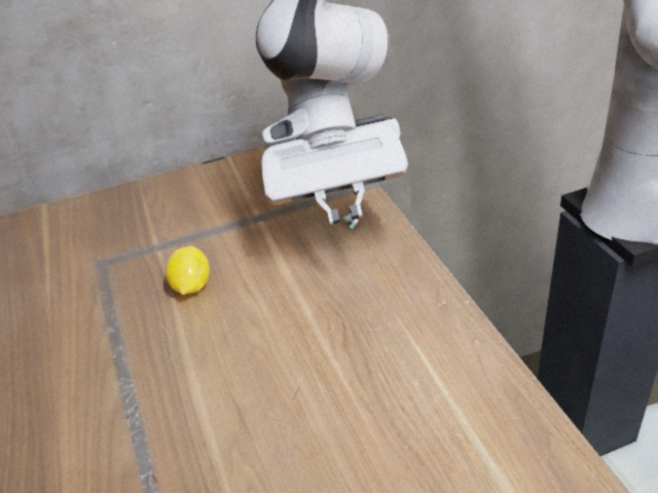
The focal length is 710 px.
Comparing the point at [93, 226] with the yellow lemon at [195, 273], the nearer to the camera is the yellow lemon at [195, 273].
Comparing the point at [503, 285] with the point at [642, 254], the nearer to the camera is the point at [642, 254].
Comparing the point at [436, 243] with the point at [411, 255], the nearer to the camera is the point at [411, 255].
